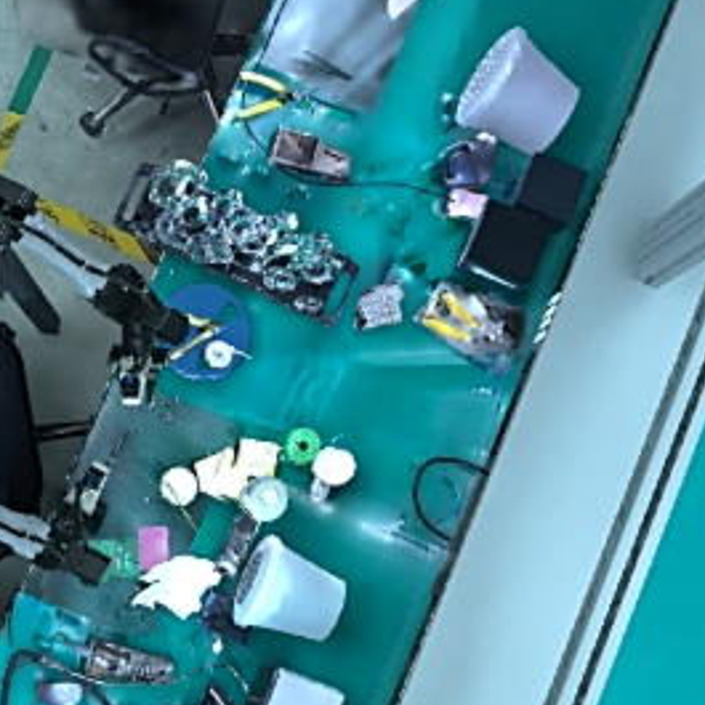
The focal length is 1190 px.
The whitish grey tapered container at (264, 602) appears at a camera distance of 2.0 m.
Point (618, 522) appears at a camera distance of 1.4 m.
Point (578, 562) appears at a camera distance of 1.7 m.
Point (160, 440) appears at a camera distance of 2.2 m.
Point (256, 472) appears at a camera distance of 2.2 m.
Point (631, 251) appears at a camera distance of 1.8 m.
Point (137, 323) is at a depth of 2.0 m.
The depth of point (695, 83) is 1.9 m.
